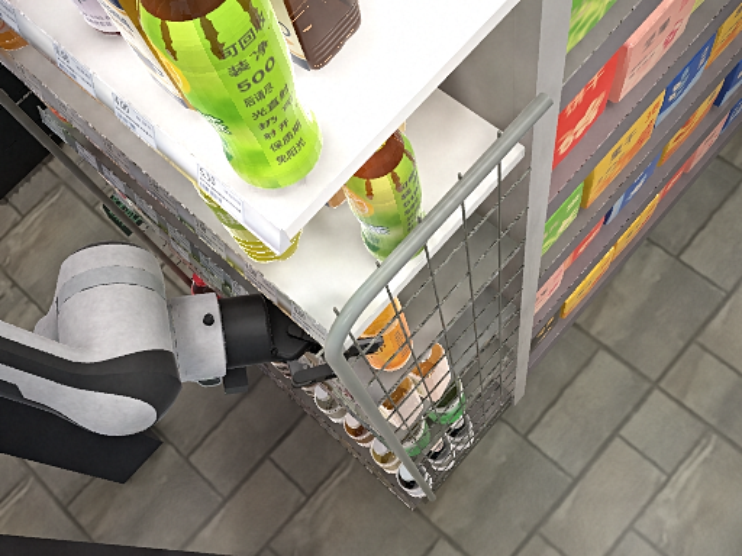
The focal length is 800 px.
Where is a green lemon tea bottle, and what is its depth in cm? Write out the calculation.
Position in the image: (251, 93)
Edge pixels: (192, 106), (288, 46)
Span in the image = √((288 − 192)² + (106 − 46)²) = 113 px
Actual span ≈ 6.2 cm
Distance = focal length × actual span ÷ span in the image = 800 × 6.2 ÷ 113 = 43.9 cm
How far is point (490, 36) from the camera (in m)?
0.681
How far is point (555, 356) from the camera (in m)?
1.987
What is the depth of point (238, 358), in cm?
81.9
